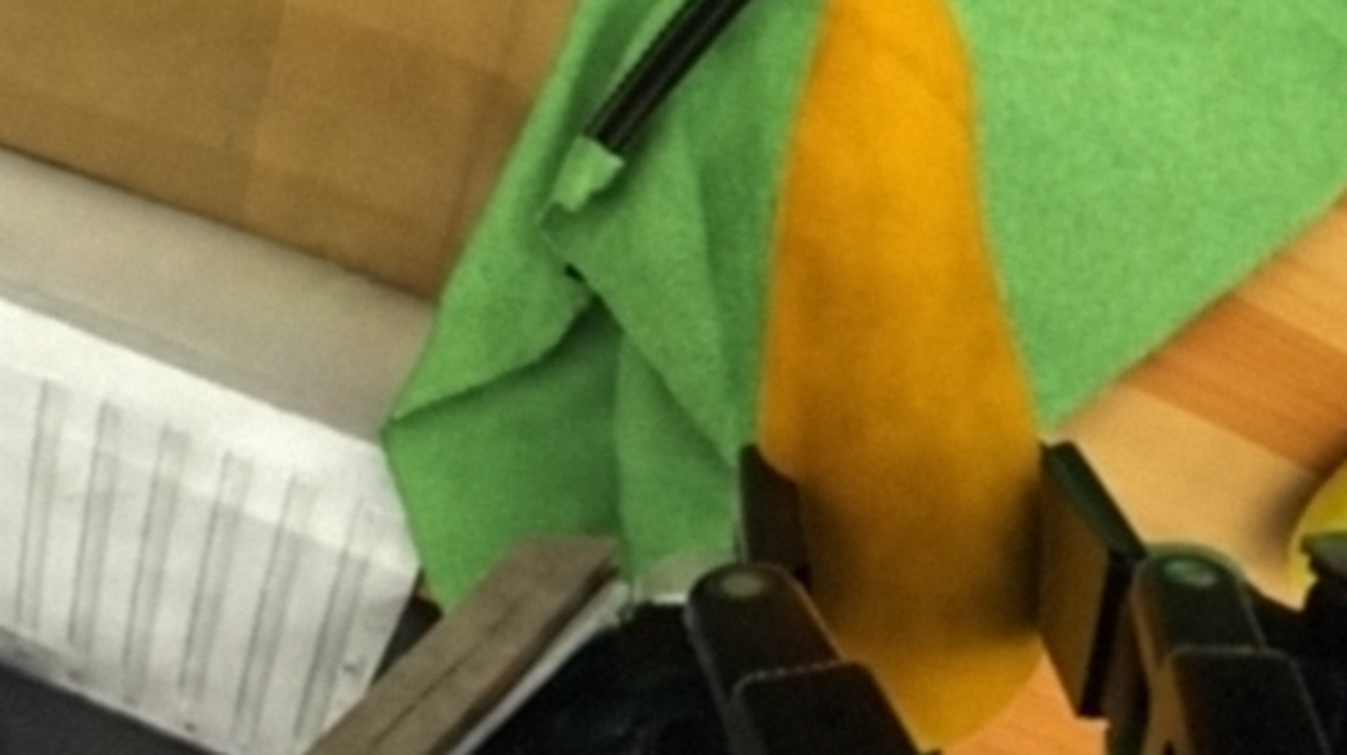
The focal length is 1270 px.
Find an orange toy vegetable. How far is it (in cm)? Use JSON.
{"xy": [945, 419], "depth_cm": 14.8}
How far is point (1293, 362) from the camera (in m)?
0.281
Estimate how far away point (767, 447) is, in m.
0.160
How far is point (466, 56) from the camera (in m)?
0.343
